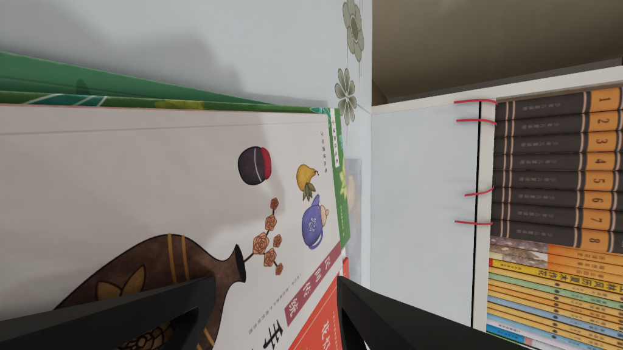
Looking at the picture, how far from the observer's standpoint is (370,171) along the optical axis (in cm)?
41.8

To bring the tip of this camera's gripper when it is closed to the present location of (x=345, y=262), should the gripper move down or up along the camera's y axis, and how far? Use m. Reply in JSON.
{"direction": "down", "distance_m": 0.064}

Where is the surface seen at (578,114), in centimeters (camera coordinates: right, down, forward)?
(36.5, -8.3, 26.9)

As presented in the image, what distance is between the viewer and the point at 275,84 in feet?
0.56

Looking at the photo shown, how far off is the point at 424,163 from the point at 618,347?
0.36 m

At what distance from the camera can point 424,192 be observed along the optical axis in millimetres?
367

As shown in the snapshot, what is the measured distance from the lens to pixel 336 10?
0.26 meters

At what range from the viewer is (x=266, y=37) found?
0.16 m

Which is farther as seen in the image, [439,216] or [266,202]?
[439,216]

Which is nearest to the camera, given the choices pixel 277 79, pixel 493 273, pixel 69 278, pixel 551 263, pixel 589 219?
pixel 69 278

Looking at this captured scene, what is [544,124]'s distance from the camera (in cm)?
28.4

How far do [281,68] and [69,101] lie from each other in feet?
0.47

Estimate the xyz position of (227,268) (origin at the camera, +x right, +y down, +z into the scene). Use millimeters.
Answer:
(-44, 49, 103)

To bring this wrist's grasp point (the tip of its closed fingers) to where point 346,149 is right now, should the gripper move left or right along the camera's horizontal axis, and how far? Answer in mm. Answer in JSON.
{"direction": "right", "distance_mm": 71}

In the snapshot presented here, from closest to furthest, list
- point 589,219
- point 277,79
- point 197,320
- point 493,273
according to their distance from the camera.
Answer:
point 197,320, point 277,79, point 589,219, point 493,273

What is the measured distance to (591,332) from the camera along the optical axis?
29.3 centimetres

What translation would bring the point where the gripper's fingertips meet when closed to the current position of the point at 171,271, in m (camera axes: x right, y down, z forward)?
(-0.041, -0.016, -0.015)

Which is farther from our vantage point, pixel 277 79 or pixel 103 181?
pixel 277 79

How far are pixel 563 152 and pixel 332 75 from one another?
34.3cm

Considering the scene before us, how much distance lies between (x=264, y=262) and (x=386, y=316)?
0.10 m

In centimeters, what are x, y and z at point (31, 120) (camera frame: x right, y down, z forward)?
(-7.5, -1.5, 5.3)

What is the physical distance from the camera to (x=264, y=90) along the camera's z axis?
0.16 meters

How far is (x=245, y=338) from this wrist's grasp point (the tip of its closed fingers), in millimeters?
46

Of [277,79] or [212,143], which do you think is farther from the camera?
[277,79]

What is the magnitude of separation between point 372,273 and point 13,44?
50.1 cm

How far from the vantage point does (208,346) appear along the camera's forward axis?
0.310ft

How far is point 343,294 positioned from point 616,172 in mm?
424
